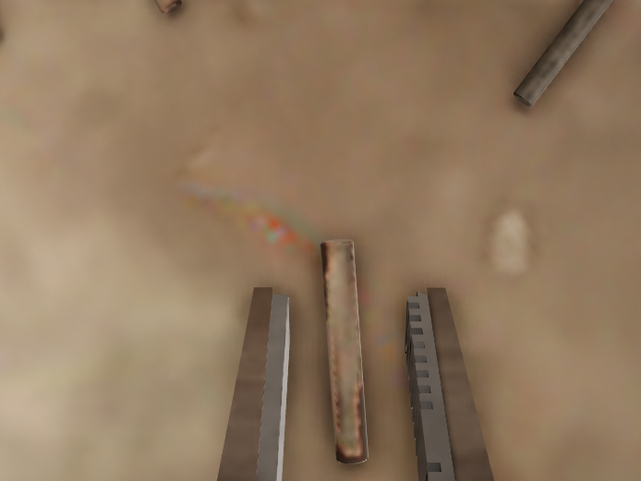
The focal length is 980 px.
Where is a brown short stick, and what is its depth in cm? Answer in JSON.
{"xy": [342, 342], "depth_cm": 18.5}
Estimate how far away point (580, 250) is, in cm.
19.0
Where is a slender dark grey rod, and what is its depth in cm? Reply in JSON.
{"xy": [529, 94], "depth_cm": 18.1}
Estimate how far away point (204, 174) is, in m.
0.188
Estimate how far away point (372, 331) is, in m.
0.192
